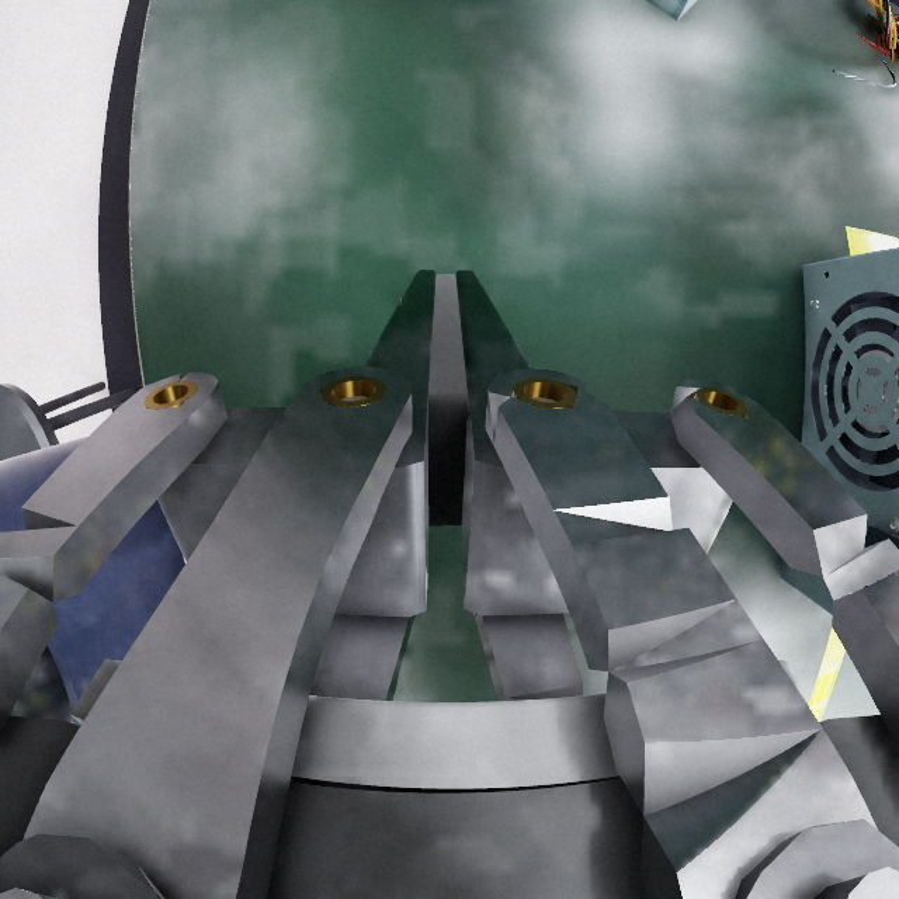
fingertip-to-point 575,270 lateral offset = right: 4.8 cm
point 576,0 along-axis offset from the jaw tips = 11.6 cm
fingertip plane to point 575,270 = 6.1 cm
point 576,0 left/right of gripper = right
end effector tip to point 684,197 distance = 12.8 cm
